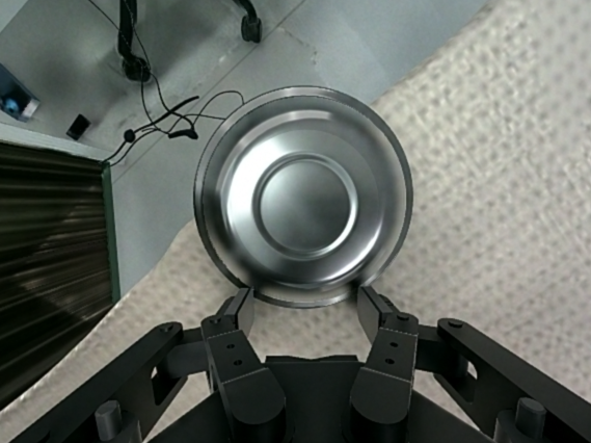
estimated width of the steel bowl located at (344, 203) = 0.127m
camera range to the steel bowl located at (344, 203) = 0.101m
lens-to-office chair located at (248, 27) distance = 0.737m
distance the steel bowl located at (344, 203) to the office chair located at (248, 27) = 0.903m
